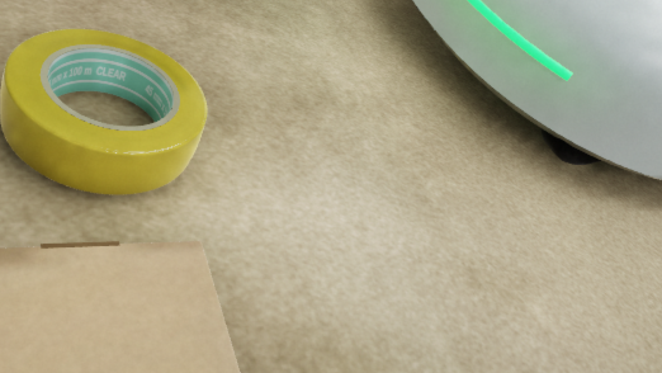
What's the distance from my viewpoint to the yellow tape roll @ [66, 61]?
380 mm
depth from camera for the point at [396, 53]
699 mm
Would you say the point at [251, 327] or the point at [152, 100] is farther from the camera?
the point at [152, 100]
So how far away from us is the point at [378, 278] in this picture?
414 mm
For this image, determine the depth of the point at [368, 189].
483 mm
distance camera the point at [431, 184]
530 mm
